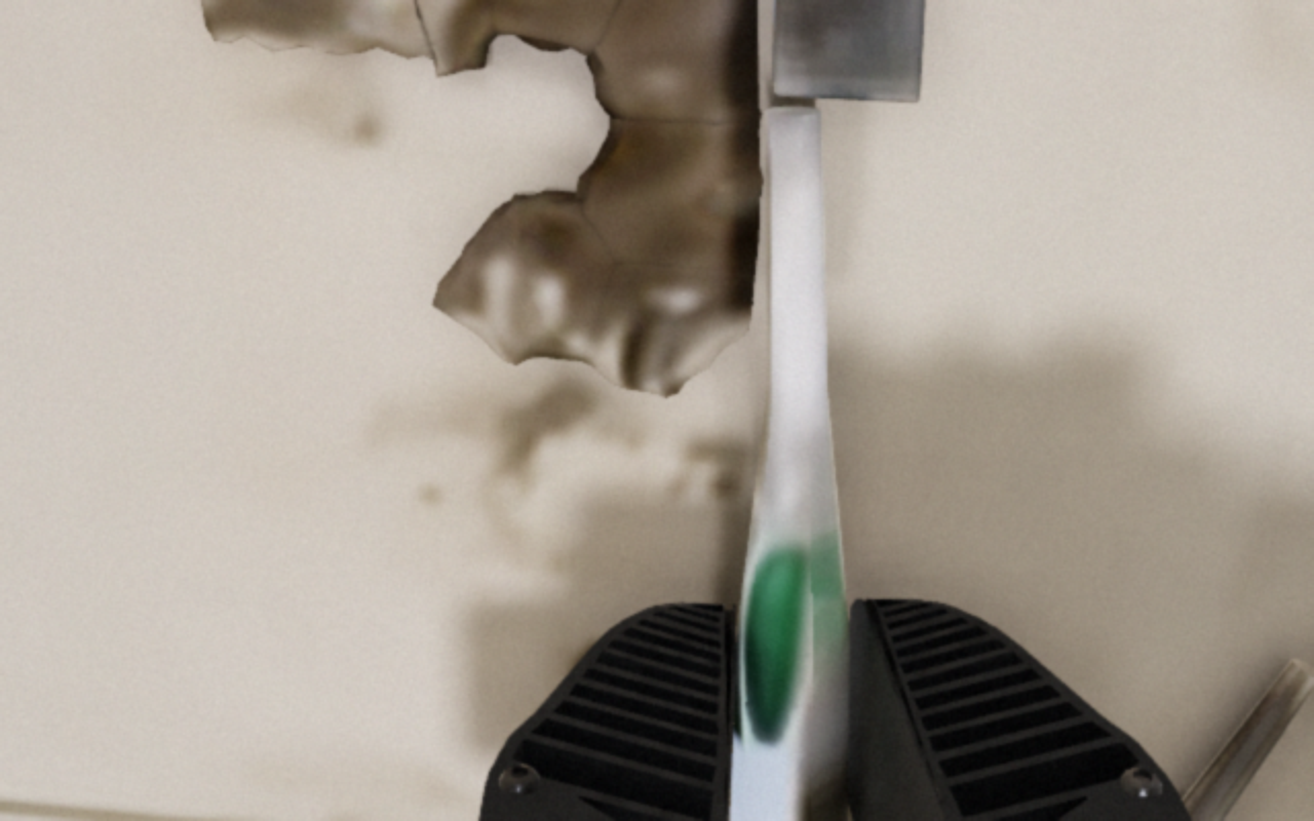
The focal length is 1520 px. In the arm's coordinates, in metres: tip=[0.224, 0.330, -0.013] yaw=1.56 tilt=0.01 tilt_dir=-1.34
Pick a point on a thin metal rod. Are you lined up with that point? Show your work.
Thin metal rod: at (1284, 702)
Going straight down, the gripper lands at: (778, 603)
Error right in the picture ≈ 0.066 m
Error up in the picture ≈ -0.011 m
Picture right, in the arm's axes = (cos(yaw), sin(yaw)) = (cos(1.56), sin(1.56)) = (0.011, 1.000)
Picture up, in the arm's axes = (-sin(yaw), cos(yaw)) = (-1.000, 0.011)
Move = error right × picture right + error up × picture up = 0.066 × (0.011, 1.000) + (-0.011) × (-1.000, 0.011) = (0.012, 0.066) m
Goal = tip + move = (0.224, 0.330) + (0.012, 0.066) = (0.236, 0.396) m
Length of the move = √(0.012² + 0.066²) = 0.067 m
Lined up (within 0.02 m)? 0.067 ≥ 0.02, so no
